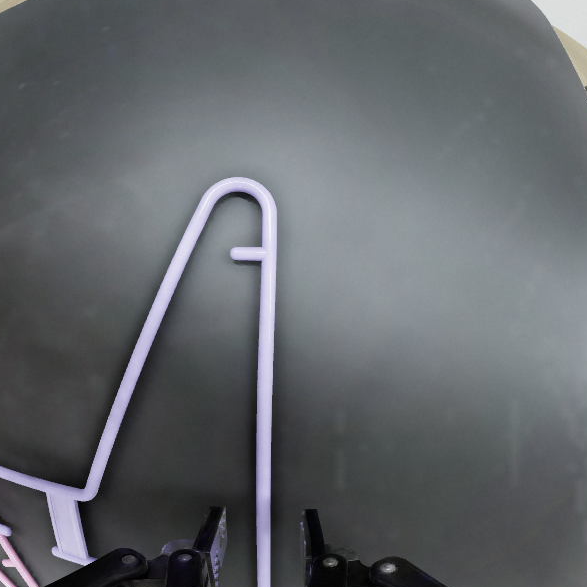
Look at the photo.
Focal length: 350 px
[request] The light purple coat hanger at (78, 553) is how far from the spot at pixel (285, 377)? Reply in plain English.
[reply] Close to 16.6 centimeters.
[request] What's the distance to the spot at pixel (492, 193) from the camera position? Reply in plain English.
[reply] 17.4 centimeters, roughly.
[request] How much farther from the viewer is the spot at pixel (222, 15) than the light purple coat hanger at (78, 553)? Reply in plain English.
[reply] Around 4.4 centimeters, I think.
